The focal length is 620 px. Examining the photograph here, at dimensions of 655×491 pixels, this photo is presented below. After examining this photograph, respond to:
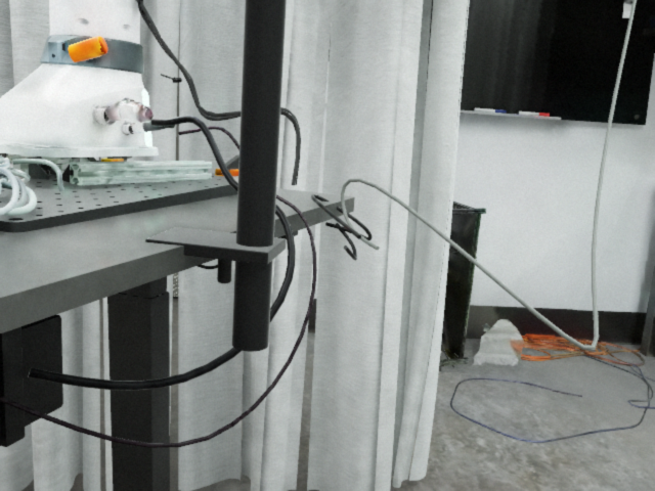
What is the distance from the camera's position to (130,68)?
0.786 m

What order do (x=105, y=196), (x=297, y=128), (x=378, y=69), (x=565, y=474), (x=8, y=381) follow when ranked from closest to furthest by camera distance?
(x=8, y=381)
(x=105, y=196)
(x=297, y=128)
(x=378, y=69)
(x=565, y=474)

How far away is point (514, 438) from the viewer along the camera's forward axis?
6.339 feet

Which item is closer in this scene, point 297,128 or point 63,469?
point 297,128

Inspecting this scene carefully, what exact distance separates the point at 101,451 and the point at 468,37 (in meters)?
1.979

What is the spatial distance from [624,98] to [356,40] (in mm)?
1689

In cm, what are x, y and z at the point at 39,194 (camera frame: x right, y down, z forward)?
(-30.4, -5.3, 65.1)

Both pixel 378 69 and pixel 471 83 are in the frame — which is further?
pixel 471 83

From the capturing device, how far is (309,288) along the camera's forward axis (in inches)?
58.36

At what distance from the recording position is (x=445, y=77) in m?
1.392

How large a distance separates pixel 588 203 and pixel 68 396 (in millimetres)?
2206

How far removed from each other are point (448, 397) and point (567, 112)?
4.206ft

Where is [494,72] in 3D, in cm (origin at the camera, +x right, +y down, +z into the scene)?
(67.6, -70.1, 249.4)

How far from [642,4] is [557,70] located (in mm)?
415

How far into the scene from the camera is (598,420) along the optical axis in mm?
2091

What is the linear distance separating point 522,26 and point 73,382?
2.395 m

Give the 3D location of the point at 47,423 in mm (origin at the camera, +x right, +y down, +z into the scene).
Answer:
(-612, 390, 1349)

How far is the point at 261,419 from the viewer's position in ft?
4.604

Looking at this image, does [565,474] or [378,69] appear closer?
[378,69]

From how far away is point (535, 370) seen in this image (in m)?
2.471

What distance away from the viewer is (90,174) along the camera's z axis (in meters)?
0.731

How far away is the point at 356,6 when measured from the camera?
52.98 inches

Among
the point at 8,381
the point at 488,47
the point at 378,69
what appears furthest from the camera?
the point at 488,47
